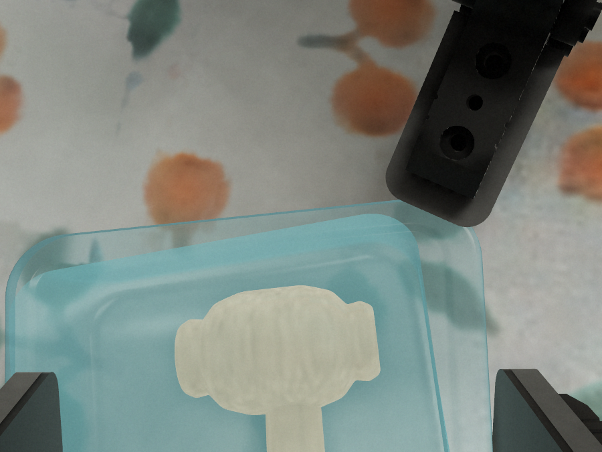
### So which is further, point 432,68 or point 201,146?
It's point 201,146.

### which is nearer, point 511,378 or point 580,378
It's point 511,378.

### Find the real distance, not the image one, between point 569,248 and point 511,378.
Roughly 7.9 cm.

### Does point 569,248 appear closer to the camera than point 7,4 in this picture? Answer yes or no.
Yes.

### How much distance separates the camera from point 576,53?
Looks like 21.9 cm.

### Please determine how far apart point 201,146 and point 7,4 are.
Best guess: 8.6 cm.

